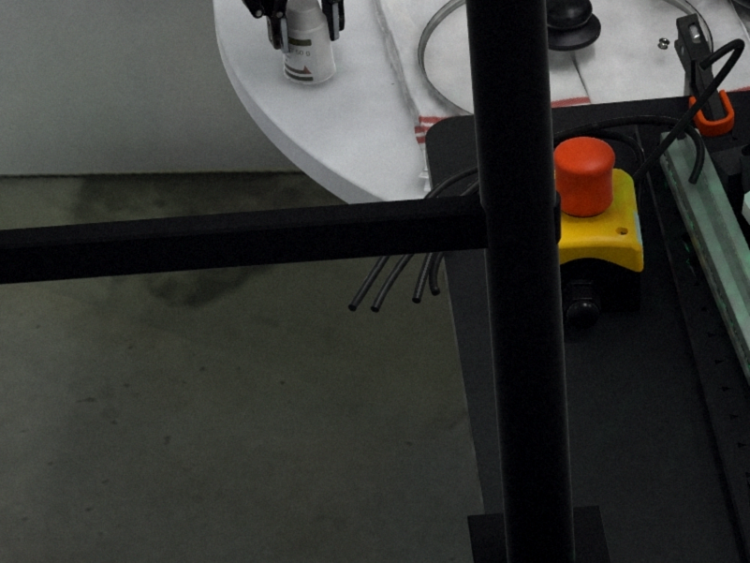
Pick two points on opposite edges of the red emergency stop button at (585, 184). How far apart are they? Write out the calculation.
Real size ≈ 4.9 cm
Edges: (583, 136), (587, 215)
Apparent size = sqrt((587 - 583)^2 + (215 - 136)^2) = 79 px
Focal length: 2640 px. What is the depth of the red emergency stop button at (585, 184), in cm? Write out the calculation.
Depth = focal length * real size / apparent size = 2640 * 4.9 / 79 = 163.7 cm
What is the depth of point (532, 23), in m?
1.244
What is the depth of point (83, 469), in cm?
288.9
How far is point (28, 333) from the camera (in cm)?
308.4
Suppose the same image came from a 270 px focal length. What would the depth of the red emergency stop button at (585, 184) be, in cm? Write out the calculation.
Depth = focal length * real size / apparent size = 270 * 4.9 / 79 = 16.7 cm
